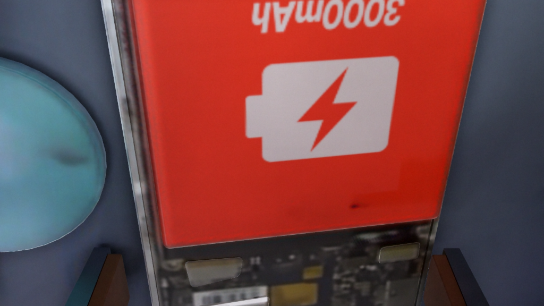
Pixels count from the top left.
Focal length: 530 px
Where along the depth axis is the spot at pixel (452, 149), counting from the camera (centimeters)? 12.0 centimetres
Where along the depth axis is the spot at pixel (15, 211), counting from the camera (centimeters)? 11.5 centimetres
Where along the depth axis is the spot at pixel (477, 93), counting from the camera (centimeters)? 12.4 centimetres
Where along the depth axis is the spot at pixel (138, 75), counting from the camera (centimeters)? 10.0 centimetres
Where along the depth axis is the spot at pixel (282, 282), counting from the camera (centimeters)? 13.4 centimetres
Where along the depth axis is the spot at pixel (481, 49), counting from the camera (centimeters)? 11.9 centimetres
